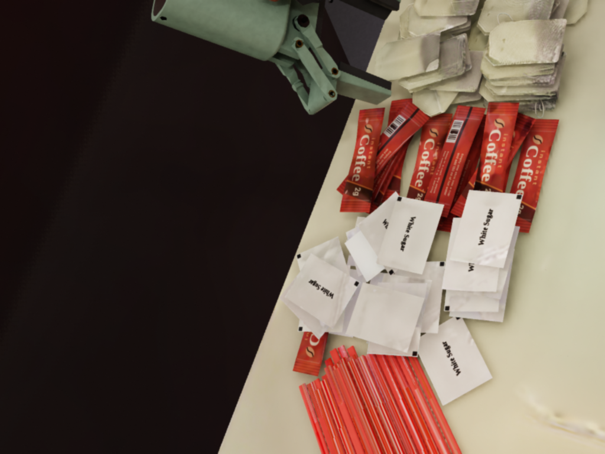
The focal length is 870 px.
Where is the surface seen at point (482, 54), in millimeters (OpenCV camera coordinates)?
(148, -142, 709)

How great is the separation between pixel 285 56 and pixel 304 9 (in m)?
0.039

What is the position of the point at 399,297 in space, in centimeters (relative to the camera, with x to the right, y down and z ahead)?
(7.4, 5.4, 66.3)

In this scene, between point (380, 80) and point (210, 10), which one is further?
point (380, 80)

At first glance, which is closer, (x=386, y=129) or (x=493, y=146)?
(x=493, y=146)

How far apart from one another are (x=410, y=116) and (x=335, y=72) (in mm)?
92

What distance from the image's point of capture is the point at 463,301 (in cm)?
65.3

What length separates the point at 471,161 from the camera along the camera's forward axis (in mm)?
696

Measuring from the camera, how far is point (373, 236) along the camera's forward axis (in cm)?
70.1

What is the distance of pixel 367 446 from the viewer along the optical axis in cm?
66.1

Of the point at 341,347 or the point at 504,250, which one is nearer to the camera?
the point at 504,250

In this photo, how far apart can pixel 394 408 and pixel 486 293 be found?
0.113 m

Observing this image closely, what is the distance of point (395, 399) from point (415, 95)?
0.844 feet

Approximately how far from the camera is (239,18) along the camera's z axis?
633mm

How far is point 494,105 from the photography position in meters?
0.689

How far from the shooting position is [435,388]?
656 millimetres

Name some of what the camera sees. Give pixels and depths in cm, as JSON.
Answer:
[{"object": "stirrer straw", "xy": [428, 395], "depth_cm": 65.7}, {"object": "white tea bag", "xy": [536, 44], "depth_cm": 66.3}, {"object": "coffee stick", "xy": [395, 133], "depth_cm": 72.9}]

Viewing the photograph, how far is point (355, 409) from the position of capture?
67.7 cm
